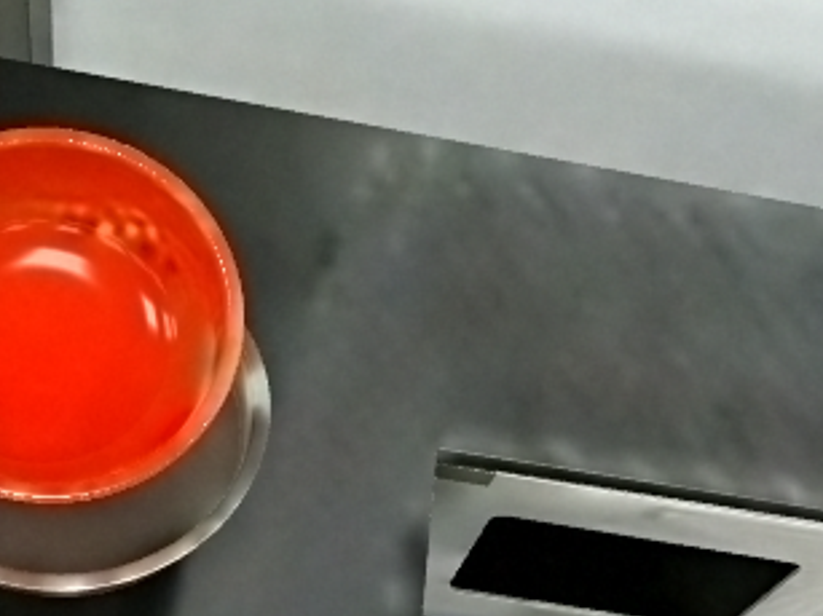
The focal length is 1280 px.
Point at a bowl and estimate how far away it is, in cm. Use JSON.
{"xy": [46, 285], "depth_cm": 42.3}
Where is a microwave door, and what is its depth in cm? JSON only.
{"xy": [757, 593], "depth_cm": 51.7}
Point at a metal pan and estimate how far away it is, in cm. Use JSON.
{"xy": [162, 526], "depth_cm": 40.2}
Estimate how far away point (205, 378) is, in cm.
40.5
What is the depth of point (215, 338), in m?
0.407
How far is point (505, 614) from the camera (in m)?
0.559
